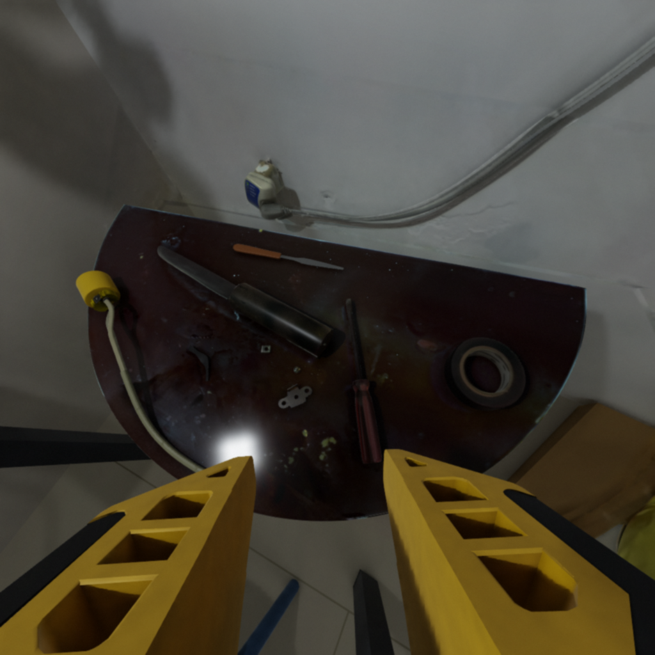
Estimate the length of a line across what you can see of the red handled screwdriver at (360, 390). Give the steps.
Real size ≈ 15.3 cm
Edge pixels: (347, 299), (372, 463)
Size in pixels = √((372 - 347)² + (463 - 299)²) = 166 px
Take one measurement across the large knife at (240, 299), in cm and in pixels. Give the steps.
Real size ≈ 3.0 cm
Edge pixels: (235, 310), (249, 284)
Size in pixels = √((249 - 235)² + (310 - 284)²) = 30 px
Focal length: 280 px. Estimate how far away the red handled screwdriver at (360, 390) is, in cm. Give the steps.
Depth = focal length × real size / size in pixels = 280 × 15.3 / 166 = 25.8 cm
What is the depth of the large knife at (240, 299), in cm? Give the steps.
Depth = focal length × real size / size in pixels = 280 × 3.0 / 30 = 28.0 cm
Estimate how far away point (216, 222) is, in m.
0.355
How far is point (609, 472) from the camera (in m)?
0.674
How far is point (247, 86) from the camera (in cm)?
41.2
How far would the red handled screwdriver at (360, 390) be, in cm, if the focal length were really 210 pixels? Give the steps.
Depth = focal length × real size / size in pixels = 210 × 15.3 / 166 = 19.4 cm
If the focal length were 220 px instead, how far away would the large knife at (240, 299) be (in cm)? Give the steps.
Depth = focal length × real size / size in pixels = 220 × 3.0 / 30 = 22.0 cm
